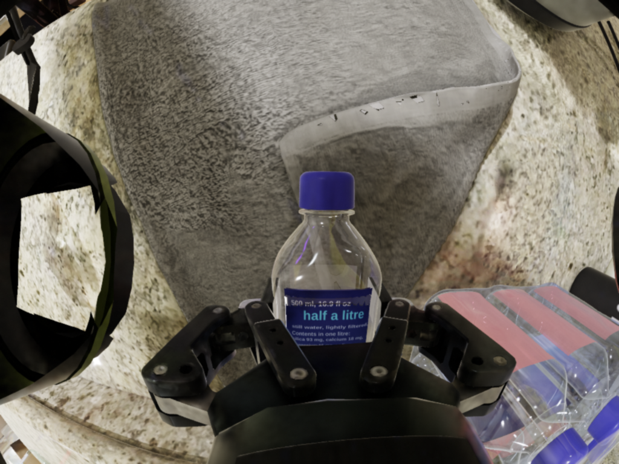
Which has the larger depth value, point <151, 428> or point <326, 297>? point <151, 428>
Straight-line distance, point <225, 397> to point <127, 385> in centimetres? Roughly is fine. 30
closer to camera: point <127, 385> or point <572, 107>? point <572, 107>
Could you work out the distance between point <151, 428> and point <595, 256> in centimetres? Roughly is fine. 58
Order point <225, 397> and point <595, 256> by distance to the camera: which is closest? point <225, 397>
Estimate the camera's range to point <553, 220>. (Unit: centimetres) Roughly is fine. 21
